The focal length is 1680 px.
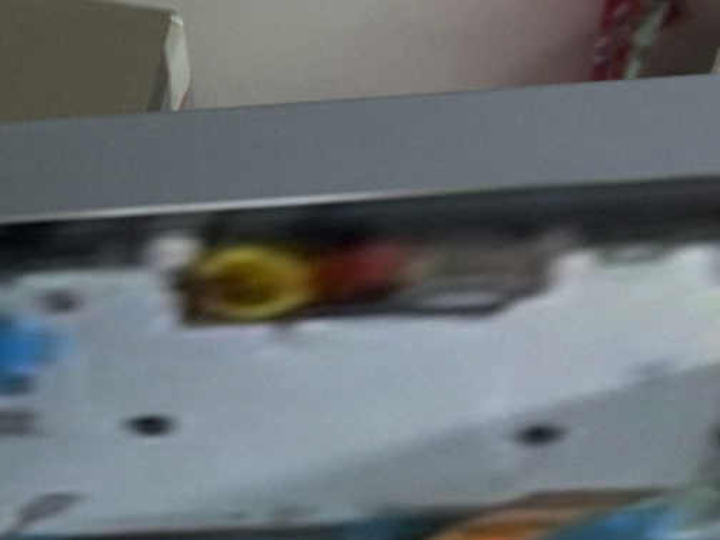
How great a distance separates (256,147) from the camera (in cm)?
11.1

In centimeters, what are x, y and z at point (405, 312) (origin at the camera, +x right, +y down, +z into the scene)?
(0.3, 0.3, 11.6)

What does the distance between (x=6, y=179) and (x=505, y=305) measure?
3.5cm

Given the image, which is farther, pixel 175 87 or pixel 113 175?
pixel 175 87

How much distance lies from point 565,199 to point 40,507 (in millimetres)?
53

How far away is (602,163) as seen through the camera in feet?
0.357

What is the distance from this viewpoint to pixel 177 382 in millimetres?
122

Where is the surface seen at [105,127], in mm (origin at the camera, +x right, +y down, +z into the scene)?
(-17, -10, 112)

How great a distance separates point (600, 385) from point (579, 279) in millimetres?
14

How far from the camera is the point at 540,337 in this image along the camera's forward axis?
0.119 meters

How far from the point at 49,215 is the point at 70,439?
25mm

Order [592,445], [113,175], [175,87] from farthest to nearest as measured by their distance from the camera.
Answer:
[175,87] → [592,445] → [113,175]

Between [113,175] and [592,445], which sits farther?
[592,445]

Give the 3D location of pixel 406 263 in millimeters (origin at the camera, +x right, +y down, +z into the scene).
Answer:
(3, 0, 112)

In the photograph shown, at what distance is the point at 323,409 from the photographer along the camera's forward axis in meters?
0.126

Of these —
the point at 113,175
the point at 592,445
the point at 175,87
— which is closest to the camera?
the point at 113,175

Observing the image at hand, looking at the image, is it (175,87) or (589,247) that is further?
(175,87)

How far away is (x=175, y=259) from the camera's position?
4.33 inches

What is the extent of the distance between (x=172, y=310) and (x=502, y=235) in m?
0.023

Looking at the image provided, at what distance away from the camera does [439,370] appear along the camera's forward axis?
122 mm

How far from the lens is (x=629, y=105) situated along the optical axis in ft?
0.367

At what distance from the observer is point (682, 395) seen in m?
0.127

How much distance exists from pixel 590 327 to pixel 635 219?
0.012 m
